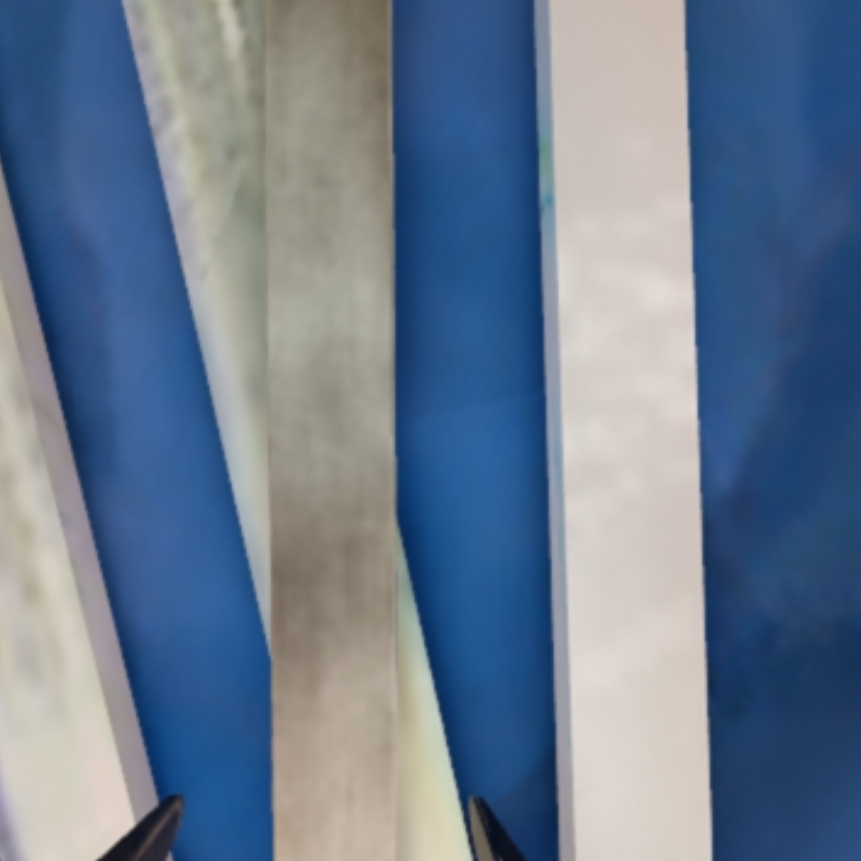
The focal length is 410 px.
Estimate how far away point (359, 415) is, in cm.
12.1
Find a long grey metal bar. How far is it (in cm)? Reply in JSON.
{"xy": [315, 786], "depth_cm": 12.2}
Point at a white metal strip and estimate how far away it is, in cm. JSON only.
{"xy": [657, 759], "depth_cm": 13.1}
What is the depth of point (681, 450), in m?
0.133
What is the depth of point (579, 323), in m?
0.131
